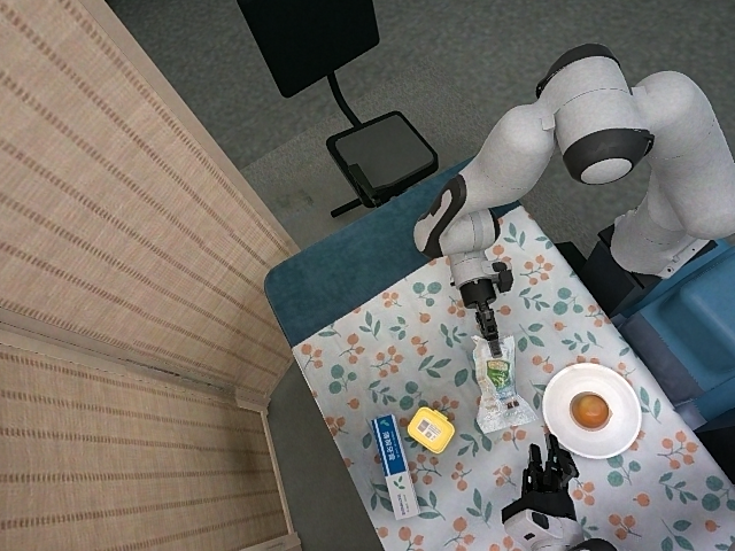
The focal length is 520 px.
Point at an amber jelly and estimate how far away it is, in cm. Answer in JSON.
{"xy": [587, 411], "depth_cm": 110.4}
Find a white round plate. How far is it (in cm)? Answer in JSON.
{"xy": [554, 396], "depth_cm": 117.0}
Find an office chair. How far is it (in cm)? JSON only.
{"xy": [371, 171], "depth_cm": 175.9}
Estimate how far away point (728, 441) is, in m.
1.210
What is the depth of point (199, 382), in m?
1.507
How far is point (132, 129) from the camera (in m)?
0.919
